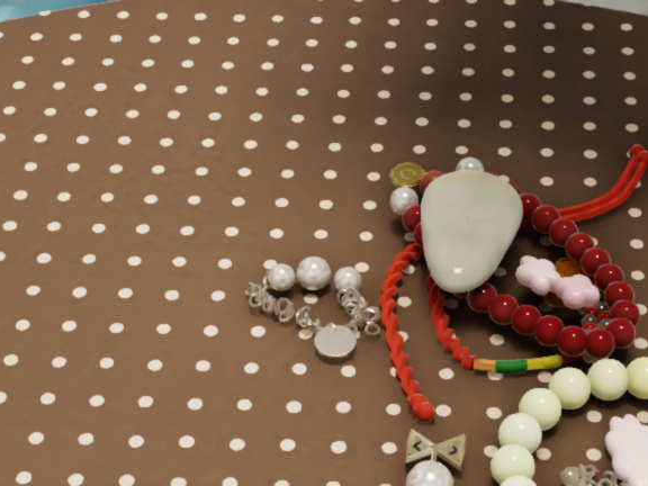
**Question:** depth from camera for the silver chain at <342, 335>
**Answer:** 0.404 m

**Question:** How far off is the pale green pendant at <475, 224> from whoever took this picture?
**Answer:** 0.407 m

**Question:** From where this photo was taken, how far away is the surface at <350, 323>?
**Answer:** 0.405 m

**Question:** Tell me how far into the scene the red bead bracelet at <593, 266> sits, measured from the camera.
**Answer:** 0.410 m

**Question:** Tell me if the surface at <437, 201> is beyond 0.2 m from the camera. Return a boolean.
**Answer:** True

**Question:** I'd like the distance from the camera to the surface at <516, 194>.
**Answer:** 0.418 m

